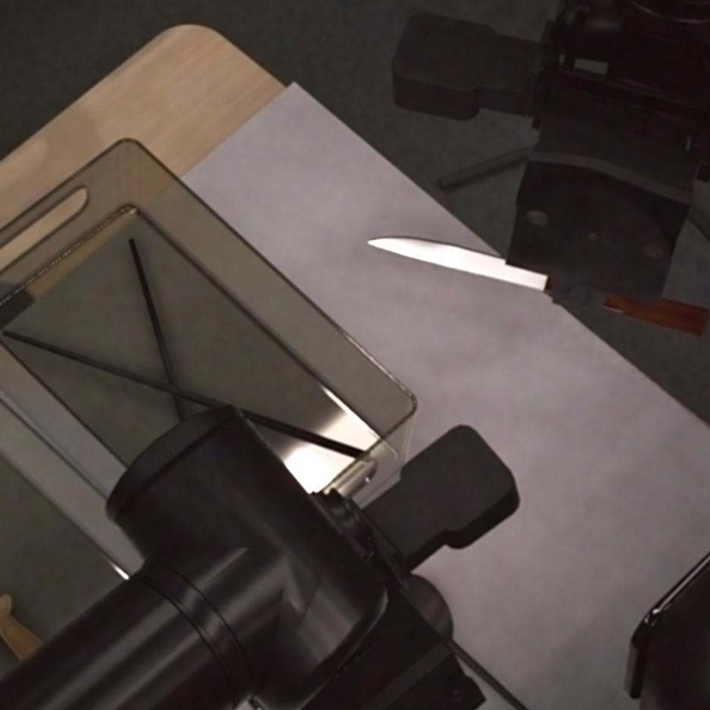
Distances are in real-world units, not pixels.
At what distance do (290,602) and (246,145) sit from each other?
59.3 centimetres

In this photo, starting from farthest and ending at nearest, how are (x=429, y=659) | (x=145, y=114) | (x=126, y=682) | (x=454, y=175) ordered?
(x=454, y=175) → (x=145, y=114) → (x=429, y=659) → (x=126, y=682)

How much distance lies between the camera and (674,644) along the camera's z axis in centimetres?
80.8

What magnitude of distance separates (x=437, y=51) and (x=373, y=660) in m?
0.332

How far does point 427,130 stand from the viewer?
2.333 metres

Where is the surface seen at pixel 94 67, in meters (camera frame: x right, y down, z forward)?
(-0.251, -0.277, 2.342)

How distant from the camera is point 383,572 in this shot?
1.226 metres

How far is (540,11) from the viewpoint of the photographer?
240.3 centimetres

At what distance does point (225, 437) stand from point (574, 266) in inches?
11.41

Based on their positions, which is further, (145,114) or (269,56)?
(269,56)

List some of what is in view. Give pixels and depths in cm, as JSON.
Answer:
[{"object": "knife", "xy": [446, 254], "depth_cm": 143.8}]

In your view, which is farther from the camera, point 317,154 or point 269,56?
point 269,56

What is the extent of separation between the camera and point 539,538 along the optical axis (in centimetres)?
146.8

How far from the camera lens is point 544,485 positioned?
1485 millimetres

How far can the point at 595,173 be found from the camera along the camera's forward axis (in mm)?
1234

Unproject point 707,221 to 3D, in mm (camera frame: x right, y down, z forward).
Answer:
(331, -125, 2290)

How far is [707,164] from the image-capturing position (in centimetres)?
128.2

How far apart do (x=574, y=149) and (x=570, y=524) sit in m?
0.311
